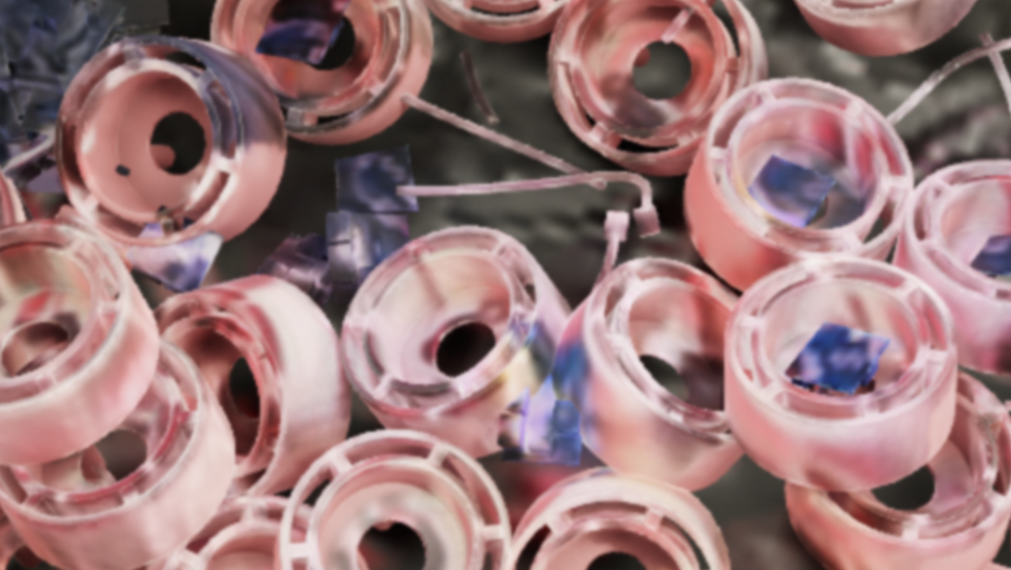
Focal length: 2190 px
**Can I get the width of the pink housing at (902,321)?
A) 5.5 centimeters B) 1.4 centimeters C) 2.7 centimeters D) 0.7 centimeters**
A) 5.5 centimeters

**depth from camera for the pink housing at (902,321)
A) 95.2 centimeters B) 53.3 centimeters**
B) 53.3 centimeters

